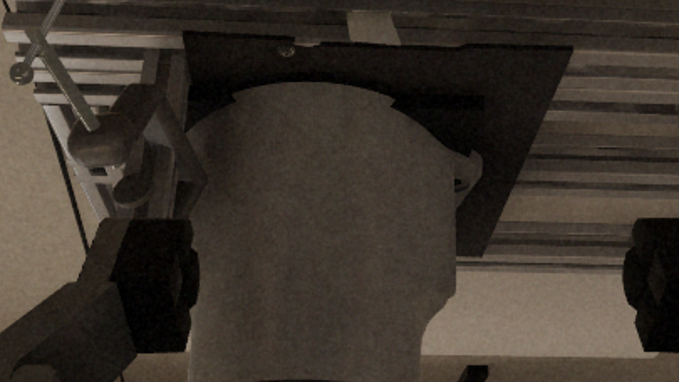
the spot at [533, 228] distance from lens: 59.0 cm.
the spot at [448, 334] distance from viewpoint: 81.6 cm.
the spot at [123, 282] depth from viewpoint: 12.8 cm.
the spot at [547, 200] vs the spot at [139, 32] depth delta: 19.5 cm.
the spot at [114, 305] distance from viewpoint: 12.9 cm.
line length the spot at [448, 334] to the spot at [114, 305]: 71.4 cm.
